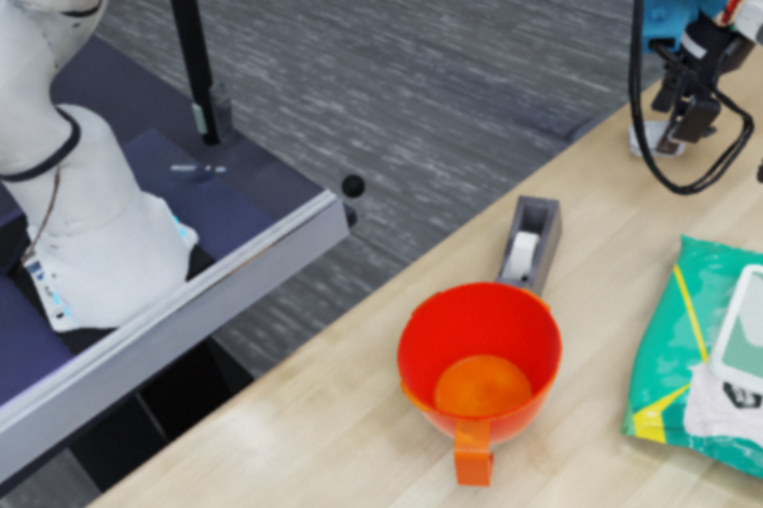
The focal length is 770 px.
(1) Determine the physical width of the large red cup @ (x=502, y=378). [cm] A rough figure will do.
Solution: 13 centimeters.
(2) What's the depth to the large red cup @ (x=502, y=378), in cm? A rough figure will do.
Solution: 70 centimeters.
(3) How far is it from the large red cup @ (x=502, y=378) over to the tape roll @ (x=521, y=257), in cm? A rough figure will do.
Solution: 11 centimeters.
